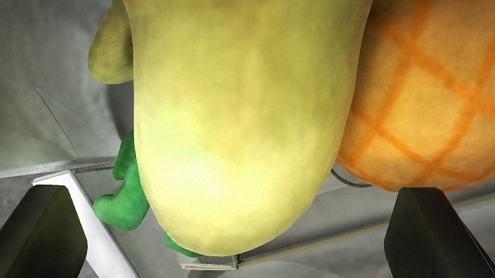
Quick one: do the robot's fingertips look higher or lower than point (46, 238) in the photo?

In the photo, the robot's fingertips appear higher than point (46, 238).

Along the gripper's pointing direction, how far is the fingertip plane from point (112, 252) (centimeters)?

I'd say 2.6 cm.

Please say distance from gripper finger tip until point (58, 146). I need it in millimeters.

About 80 mm from point (58, 146).

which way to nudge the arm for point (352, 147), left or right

Right, no doubt.

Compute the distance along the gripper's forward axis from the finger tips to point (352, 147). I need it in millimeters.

25 mm more.

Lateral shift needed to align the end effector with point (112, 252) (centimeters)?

4.8 cm to the left, more or less.

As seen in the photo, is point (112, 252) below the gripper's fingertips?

Yes.

